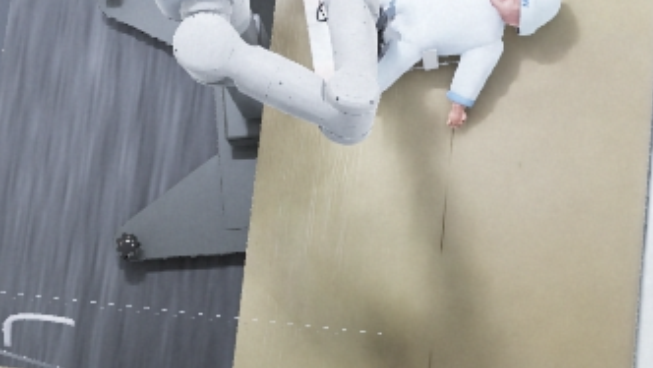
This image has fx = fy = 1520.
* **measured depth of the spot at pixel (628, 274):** 3.12 meters
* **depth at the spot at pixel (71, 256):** 4.02 meters
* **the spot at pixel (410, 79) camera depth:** 3.24 meters
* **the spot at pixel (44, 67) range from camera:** 4.13 meters
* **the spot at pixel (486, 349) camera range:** 3.11 meters
